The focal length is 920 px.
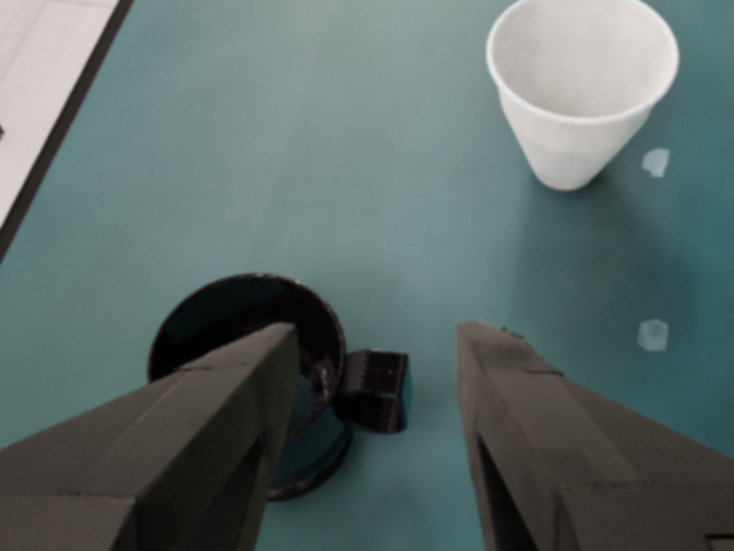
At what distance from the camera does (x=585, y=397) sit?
4.73 inches

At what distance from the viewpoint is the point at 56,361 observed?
42.1 centimetres

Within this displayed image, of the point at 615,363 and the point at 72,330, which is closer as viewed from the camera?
the point at 615,363

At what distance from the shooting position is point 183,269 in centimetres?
44.2

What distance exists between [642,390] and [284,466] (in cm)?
15.8

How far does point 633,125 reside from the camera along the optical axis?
0.39 m

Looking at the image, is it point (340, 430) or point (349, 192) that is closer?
point (340, 430)

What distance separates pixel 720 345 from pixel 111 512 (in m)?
0.36

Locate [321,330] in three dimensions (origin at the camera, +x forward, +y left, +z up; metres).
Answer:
(0.374, 0.018, -0.022)

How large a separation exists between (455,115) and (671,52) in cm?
12.5

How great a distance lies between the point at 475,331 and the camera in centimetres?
15.4

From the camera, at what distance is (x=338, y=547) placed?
14.33 inches

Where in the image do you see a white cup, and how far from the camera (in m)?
[587, 62], 0.433 m

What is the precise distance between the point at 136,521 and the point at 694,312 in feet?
1.18

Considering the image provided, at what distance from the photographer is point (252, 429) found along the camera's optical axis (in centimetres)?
13.3

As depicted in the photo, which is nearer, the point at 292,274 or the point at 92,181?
the point at 292,274

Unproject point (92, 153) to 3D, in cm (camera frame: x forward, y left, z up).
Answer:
(48.6, 14.3, 6.4)

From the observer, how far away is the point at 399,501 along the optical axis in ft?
1.22
